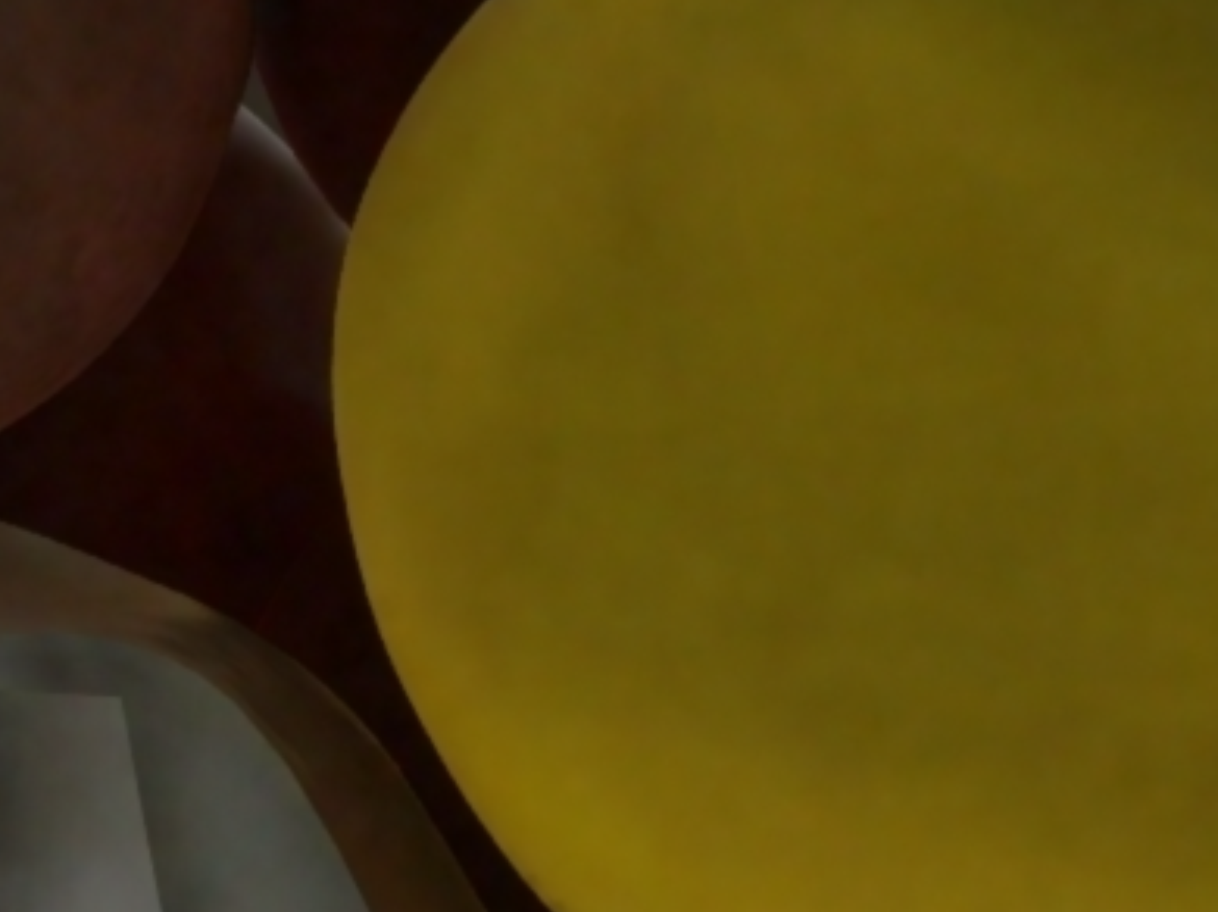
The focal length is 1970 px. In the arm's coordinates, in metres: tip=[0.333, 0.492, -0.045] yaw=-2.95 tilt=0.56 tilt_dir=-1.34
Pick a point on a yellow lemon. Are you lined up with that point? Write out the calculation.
Yellow lemon: at (1007, 213)
Where the gripper would land: (1032, 770)
Gap right in the image: about -0.001 m
Gap up in the image: about 0.021 m
Image right, in the arm's axes = (cos(yaw), sin(yaw)) = (cos(-2.95), sin(-2.95)) = (-0.982, -0.190)
Image up, in the arm's axes = (-sin(yaw), cos(yaw)) = (0.190, -0.982)
Move = gap right * image right + gap up * image up = -0.001 * (-0.982, -0.190) + 0.021 * (0.190, -0.982) = (0.005, -0.020) m
Target = tip + move = (0.333, 0.492) + (0.005, -0.020) = (0.338, 0.472) m
Length of the move = sqrt(0.005^2 + (-0.020)^2) = 0.021 m
Lined up (within 0.02 m)? 0.021 >= 0.02, so no
